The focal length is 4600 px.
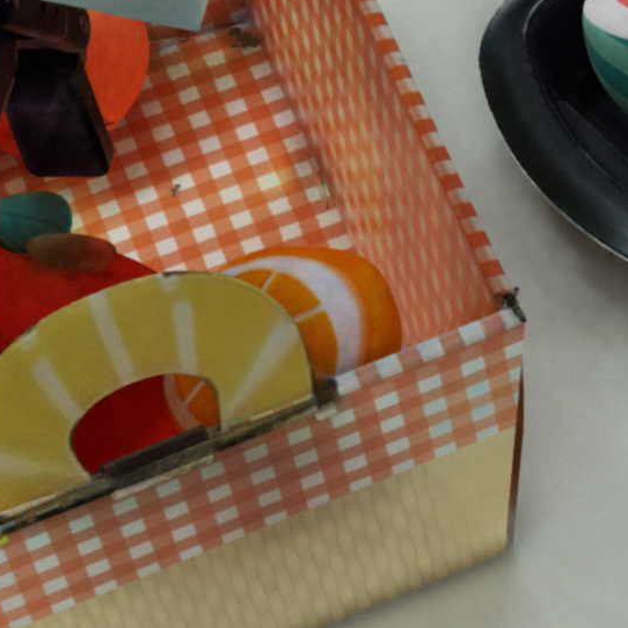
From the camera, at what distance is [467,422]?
1070 millimetres

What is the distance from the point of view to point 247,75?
1.256 m

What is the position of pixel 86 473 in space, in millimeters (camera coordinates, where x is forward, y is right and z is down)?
(1036, -51, 36)

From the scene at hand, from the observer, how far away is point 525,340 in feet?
3.857

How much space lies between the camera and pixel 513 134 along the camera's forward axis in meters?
1.186

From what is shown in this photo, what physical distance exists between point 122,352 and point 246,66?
0.239 meters

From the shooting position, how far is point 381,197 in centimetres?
114.9

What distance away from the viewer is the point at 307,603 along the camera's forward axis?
43.78 inches

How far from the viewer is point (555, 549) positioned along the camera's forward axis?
3.690ft

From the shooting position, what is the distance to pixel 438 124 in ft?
4.062

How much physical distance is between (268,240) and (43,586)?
17.9 cm

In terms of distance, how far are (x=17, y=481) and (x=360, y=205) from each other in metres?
0.175

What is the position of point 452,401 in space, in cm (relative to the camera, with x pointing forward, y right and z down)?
(105.9, 3.2, 2.0)

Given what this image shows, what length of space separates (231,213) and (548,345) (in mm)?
101

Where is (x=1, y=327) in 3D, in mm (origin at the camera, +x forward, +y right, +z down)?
(1109, -75, 3)

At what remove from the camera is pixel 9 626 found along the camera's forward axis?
1069 millimetres

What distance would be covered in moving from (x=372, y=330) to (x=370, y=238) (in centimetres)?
10.6

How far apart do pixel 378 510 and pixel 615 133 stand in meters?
0.173
